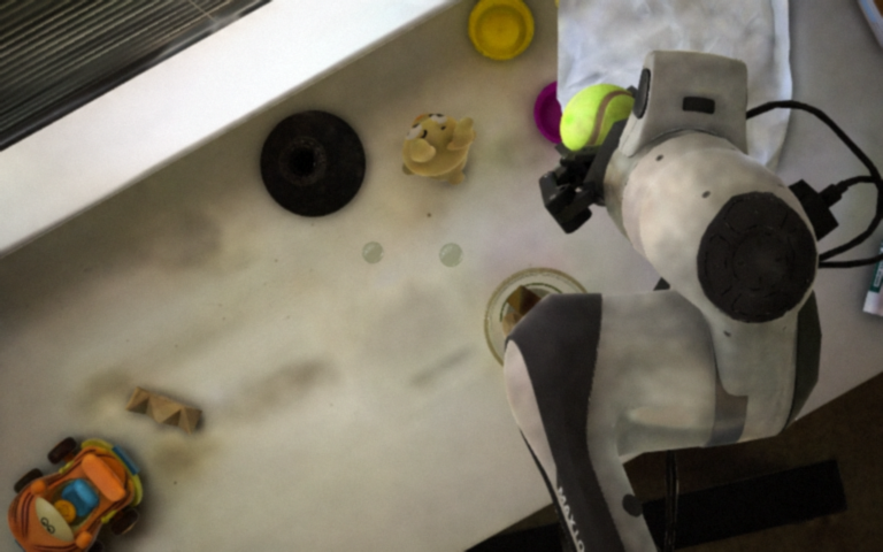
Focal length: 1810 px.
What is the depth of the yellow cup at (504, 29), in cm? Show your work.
Physical span ≈ 6.1 cm
Opposite edges: (468, 29), (533, 29)
Apparent span = 533 − 468 = 65 px
Depth = focal length × physical span / apparent span = 1810 × 6.1 / 65 = 169.9 cm
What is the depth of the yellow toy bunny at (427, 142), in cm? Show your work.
Physical span ≈ 5.5 cm
Opposite edges: (406, 138), (467, 152)
Apparent span = √((467 − 406)² + (152 − 138)²) = 63 px
Depth = focal length × physical span / apparent span = 1810 × 5.5 / 63 = 158.0 cm
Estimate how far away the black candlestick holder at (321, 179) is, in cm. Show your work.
Physical span ≈ 9.7 cm
Opposite edges: (312, 110), (312, 217)
Apparent span = 217 − 110 = 107 px
Depth = focal length × physical span / apparent span = 1810 × 9.7 / 107 = 164.1 cm
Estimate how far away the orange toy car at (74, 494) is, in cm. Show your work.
Physical span ≈ 11.0 cm
Opposite edges: (17, 494), (142, 494)
Apparent span = 142 − 17 = 125 px
Depth = focal length × physical span / apparent span = 1810 × 11.0 / 125 = 159.3 cm
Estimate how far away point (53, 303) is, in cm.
165.6
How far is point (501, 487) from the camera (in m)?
1.652
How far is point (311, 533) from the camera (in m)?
1.657
